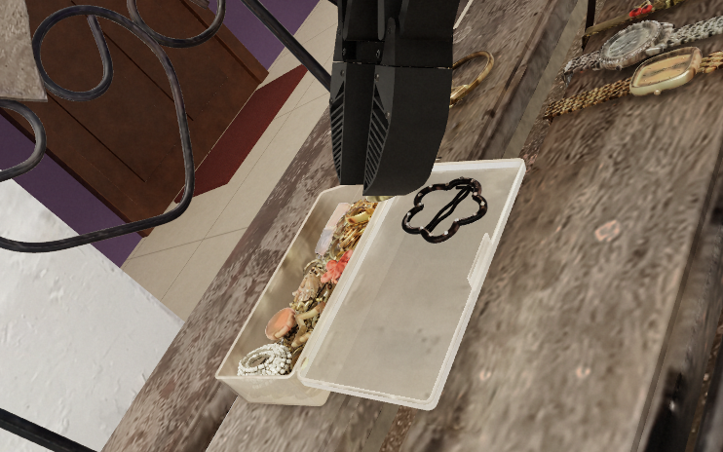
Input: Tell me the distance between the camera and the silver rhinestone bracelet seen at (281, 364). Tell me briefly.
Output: Close to 36 cm.
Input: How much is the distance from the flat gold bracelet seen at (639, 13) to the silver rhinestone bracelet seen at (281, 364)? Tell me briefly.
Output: 28 cm or so.
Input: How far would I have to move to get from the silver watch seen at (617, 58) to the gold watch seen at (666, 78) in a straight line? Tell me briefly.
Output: Straight line: 4 cm.
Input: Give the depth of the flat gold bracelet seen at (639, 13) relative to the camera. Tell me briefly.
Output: 42 cm, roughly.
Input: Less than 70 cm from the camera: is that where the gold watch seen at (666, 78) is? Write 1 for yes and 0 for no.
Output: 1
